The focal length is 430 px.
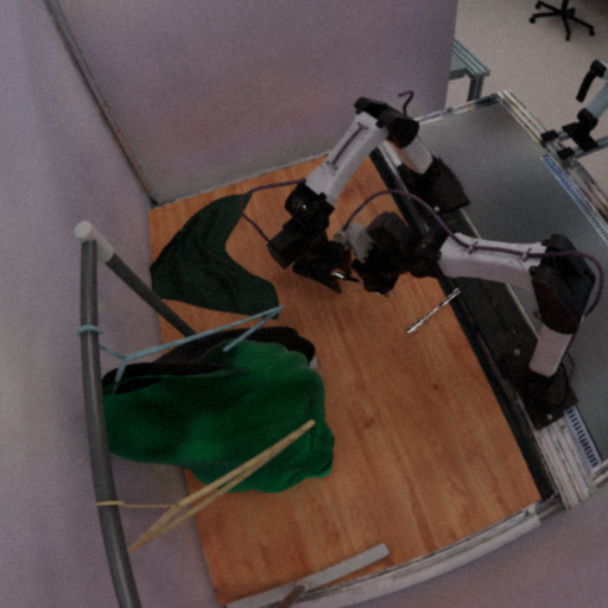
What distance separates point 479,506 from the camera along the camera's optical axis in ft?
2.62

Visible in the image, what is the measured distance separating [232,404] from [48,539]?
0.28 metres

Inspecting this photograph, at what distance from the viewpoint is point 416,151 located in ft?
2.95

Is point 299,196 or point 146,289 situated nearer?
point 146,289

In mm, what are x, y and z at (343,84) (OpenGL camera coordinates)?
(118, 629, -1113)

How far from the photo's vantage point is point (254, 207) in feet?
3.92

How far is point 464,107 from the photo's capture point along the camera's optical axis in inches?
50.62

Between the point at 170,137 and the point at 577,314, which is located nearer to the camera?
the point at 577,314

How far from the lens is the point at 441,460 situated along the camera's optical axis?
0.86 metres

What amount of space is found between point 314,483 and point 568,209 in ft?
3.26

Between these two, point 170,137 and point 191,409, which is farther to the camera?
point 170,137

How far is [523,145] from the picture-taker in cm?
117.5

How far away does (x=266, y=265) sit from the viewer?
1.11 m

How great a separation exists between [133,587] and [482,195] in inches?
46.54

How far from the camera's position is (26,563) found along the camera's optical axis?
0.33 meters

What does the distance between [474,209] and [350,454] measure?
2.361 feet

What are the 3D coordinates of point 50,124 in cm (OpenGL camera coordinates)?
(-48.1, 31.0, -64.8)

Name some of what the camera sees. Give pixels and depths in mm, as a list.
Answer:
- green shirt [232, 450]: 539 mm
- dark green napkin [189, 252]: 1150 mm
